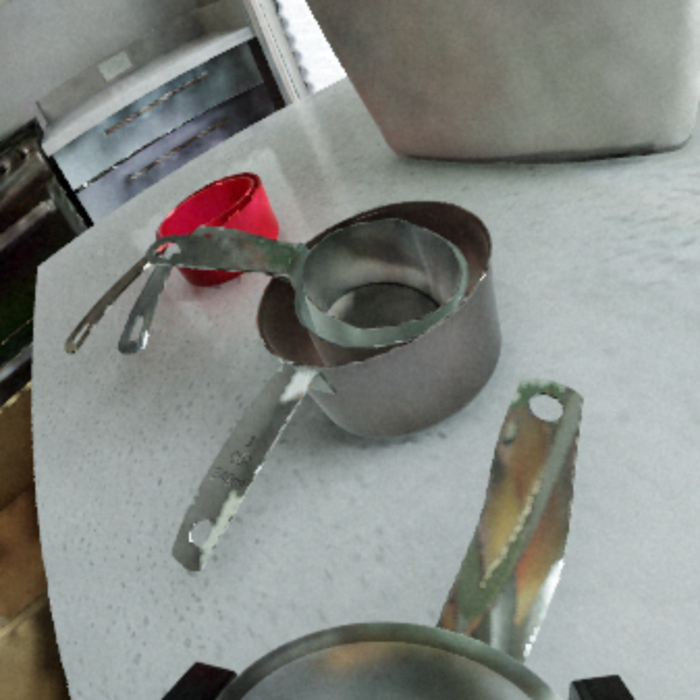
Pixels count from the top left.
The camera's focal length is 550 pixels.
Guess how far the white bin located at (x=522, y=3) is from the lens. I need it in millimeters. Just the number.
212
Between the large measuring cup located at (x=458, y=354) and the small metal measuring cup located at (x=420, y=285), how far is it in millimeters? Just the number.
55
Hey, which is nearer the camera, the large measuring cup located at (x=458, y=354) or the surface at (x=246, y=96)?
large measuring cup located at (x=458, y=354)
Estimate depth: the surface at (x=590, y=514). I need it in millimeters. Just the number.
146
